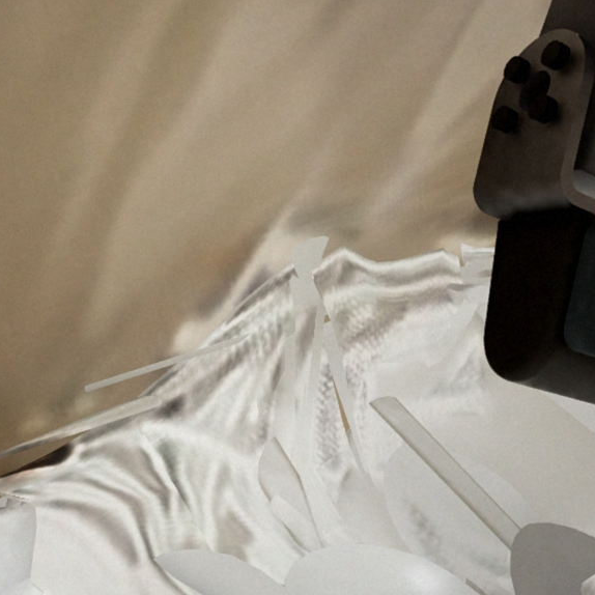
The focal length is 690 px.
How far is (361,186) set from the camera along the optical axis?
153 millimetres

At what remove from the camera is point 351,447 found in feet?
0.589

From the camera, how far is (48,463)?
14.4cm

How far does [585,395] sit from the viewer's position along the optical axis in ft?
0.335

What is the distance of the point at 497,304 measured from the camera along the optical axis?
10.6 cm

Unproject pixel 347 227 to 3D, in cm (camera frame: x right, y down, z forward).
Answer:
(1.2, -1.6, 15.7)

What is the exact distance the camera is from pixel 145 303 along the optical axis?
14.0 cm

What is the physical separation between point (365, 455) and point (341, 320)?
0.034m

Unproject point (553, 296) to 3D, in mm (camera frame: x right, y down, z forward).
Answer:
(36, 0, 95)

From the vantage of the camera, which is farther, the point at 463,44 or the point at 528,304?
the point at 463,44

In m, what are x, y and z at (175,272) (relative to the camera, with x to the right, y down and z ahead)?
(-0.025, -0.005, 0.140)

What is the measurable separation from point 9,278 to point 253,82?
0.186 ft

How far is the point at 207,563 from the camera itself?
115 millimetres

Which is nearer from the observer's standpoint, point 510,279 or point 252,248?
point 510,279

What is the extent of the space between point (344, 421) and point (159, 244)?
0.084 meters

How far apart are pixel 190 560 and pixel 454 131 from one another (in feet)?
0.352

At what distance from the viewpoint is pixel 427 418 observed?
0.545 feet

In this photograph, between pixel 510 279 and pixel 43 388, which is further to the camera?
pixel 43 388

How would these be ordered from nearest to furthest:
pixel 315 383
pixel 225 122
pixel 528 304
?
pixel 528 304 < pixel 225 122 < pixel 315 383

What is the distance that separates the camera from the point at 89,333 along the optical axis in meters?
0.138

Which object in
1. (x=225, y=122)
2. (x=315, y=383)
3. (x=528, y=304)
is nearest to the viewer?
(x=528, y=304)

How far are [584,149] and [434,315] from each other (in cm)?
7.5
